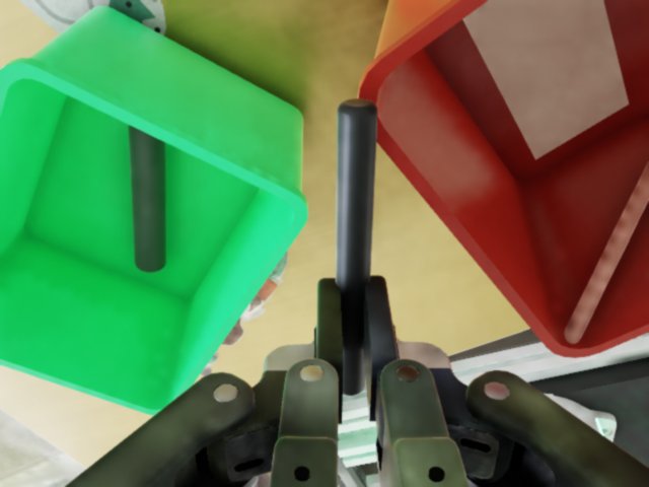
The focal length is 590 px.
- Identify the one closer to the camera: the pinkish-brown rod near [628, 222] or the dark grey marker near [151, 165].
- The pinkish-brown rod
- I'm trying to figure out if the spot at pixel [482, 408] or the spot at pixel [304, 296] is closer to the camera. Which?
- The spot at pixel [482, 408]
- In this picture, how far from the camera is the spot at pixel [549, 115]? Report lengths in millimeters.
- 253 mm
